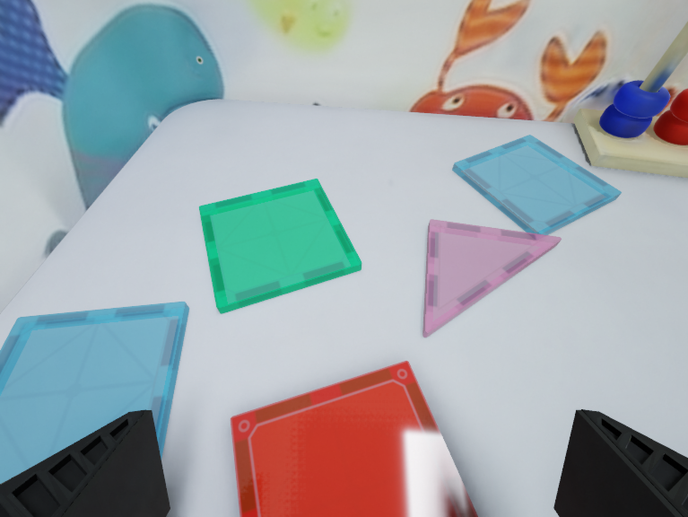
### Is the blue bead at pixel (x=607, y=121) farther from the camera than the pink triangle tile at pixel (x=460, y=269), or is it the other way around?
The blue bead

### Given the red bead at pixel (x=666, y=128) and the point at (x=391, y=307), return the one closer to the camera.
The point at (x=391, y=307)

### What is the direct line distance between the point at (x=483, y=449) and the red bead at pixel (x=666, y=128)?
259 millimetres

